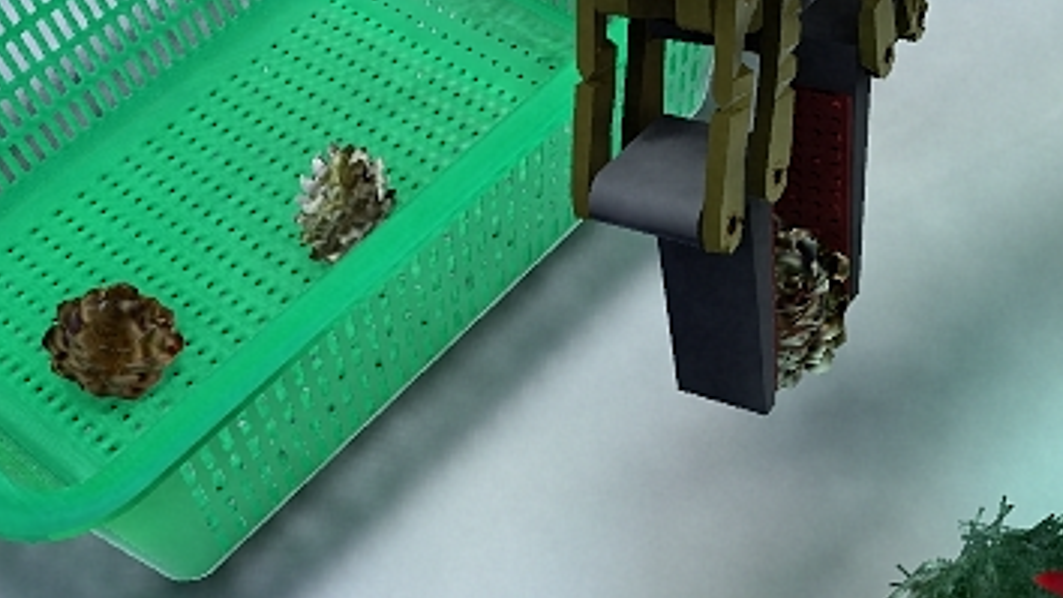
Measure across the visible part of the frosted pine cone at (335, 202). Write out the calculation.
Real size: about 4.4 cm
Opposite edges: (299, 239), (382, 156)
Size in the image = sqrt((382 - 299)^2 + (239 - 156)^2) = 117 px
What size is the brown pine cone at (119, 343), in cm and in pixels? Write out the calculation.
Real size: about 4.2 cm
Opposite edges: (57, 308), (162, 368)
Size in the image = sqrt((162 - 57)^2 + (368 - 308)^2) = 121 px
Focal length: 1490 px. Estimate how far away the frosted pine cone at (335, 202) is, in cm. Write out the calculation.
Depth = focal length * real size / size in the image = 1490 * 4.4 / 117 = 56.0 cm
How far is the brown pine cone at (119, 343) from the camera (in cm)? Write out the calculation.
Depth = focal length * real size / size in the image = 1490 * 4.2 / 121 = 51.7 cm
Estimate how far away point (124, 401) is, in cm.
54.0
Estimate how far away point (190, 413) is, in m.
0.41
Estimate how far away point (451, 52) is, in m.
0.64
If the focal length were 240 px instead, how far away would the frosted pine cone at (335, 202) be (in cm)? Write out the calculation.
Depth = focal length * real size / size in the image = 240 * 4.4 / 117 = 9.0 cm
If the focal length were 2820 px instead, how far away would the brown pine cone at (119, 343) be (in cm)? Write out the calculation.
Depth = focal length * real size / size in the image = 2820 * 4.2 / 121 = 97.9 cm
